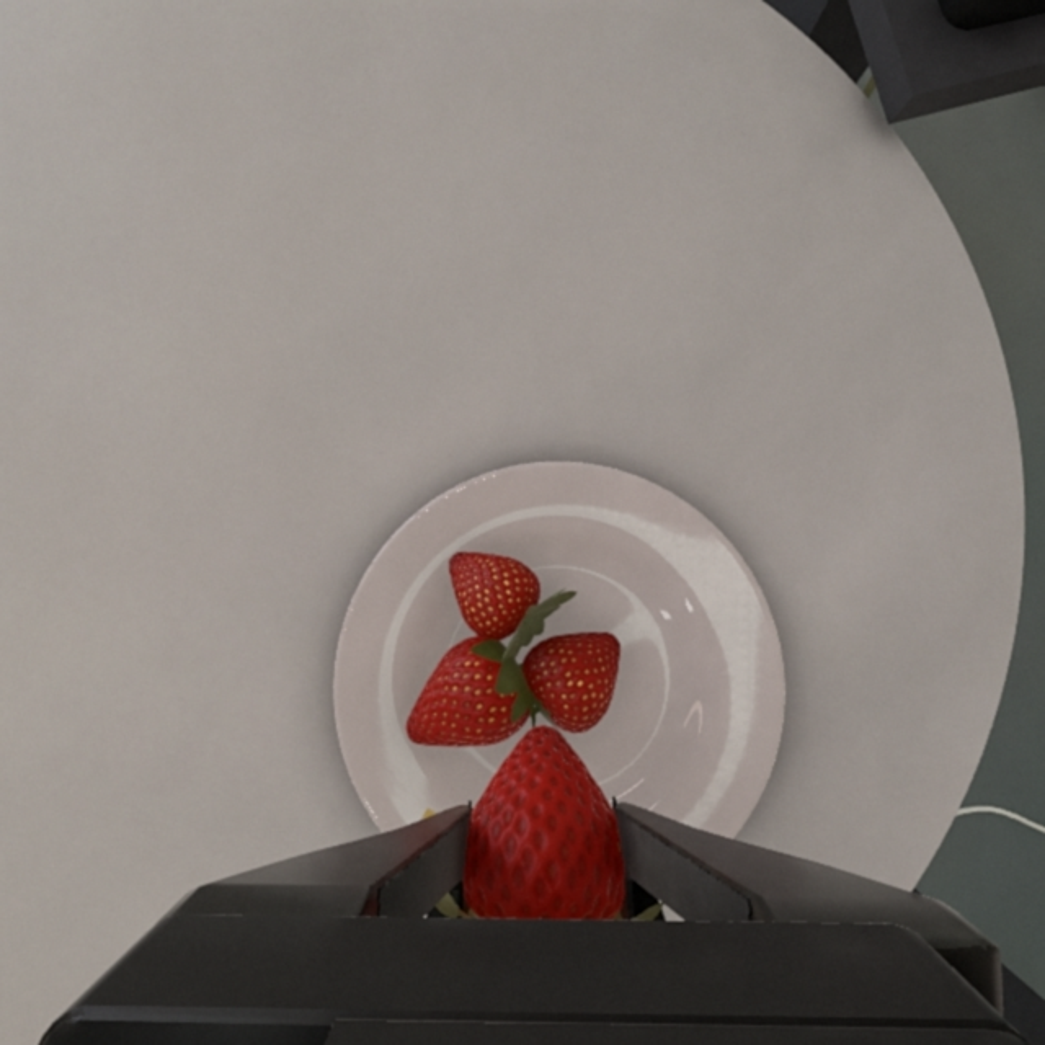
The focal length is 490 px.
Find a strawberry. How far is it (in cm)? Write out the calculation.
Pixel: (557, 675)
Edge pixels: (571, 633), (571, 733)
Size in pixels = 733 − 633 = 100 px
True size ≈ 3.1 cm
Distance from the camera = focal length × true size / size in pixels = 490 × 3.1 / 100 = 15.2 cm
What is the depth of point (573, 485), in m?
0.174
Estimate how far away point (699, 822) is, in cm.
16.7
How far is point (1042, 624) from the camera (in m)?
0.861
